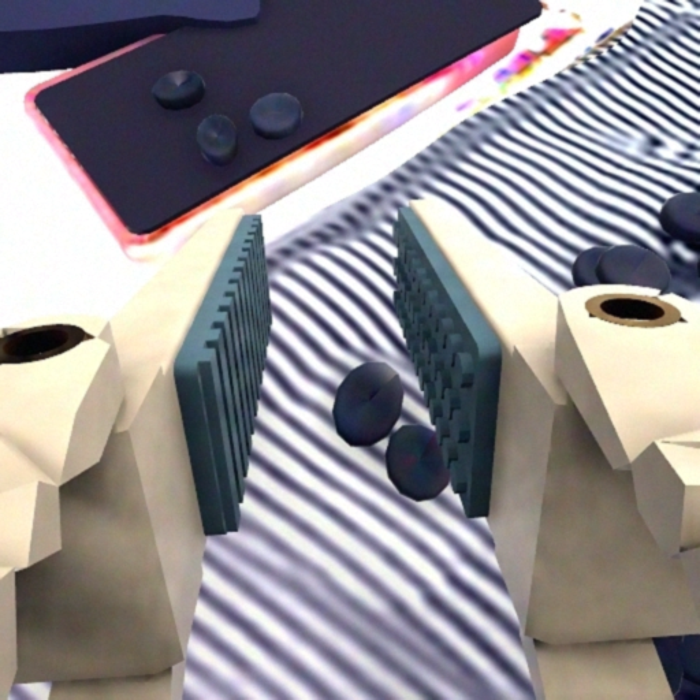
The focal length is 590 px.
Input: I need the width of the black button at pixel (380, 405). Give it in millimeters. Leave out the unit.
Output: 14
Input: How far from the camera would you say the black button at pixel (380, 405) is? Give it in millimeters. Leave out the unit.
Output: 123
